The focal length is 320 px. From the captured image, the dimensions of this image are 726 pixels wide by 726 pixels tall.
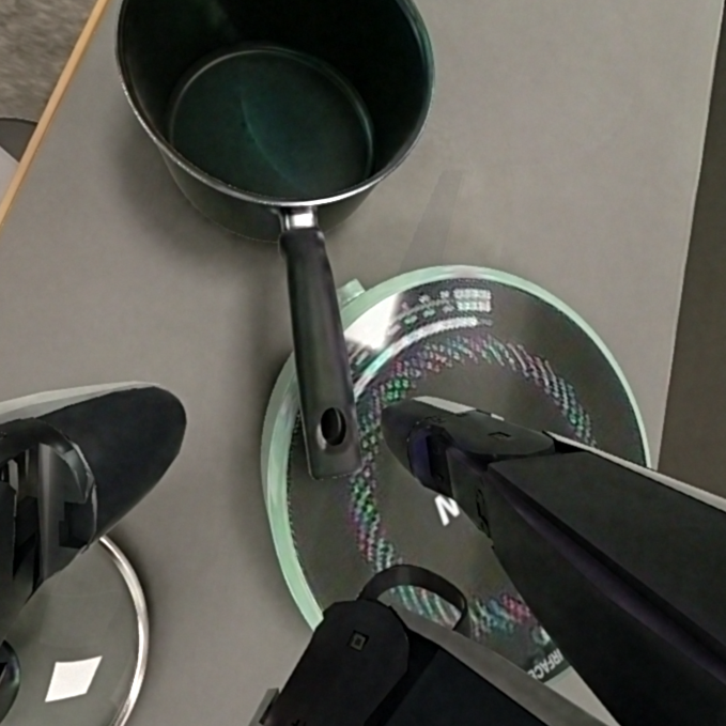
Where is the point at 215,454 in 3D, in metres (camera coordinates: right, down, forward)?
(-0.121, 0.066, 0.230)

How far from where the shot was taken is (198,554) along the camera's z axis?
0.228 meters

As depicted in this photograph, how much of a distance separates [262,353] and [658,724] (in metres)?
0.238

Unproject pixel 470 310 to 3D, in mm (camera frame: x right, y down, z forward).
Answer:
(60, -39, 228)

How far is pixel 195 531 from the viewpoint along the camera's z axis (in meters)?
0.226

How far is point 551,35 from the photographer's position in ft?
1.143

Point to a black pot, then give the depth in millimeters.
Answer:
(308, 126), 249 millimeters

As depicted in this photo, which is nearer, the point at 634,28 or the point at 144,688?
the point at 144,688

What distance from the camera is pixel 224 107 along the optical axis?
0.725ft

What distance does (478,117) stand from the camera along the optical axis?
0.316 metres

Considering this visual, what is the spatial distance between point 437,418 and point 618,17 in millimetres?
555

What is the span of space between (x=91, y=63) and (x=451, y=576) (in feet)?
1.477

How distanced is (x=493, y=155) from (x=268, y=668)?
1.550ft

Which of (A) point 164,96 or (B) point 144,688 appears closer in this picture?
(A) point 164,96

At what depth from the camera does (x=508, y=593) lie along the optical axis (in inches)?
9.31

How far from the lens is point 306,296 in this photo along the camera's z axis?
0.533ft

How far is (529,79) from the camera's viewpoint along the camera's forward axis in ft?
1.110
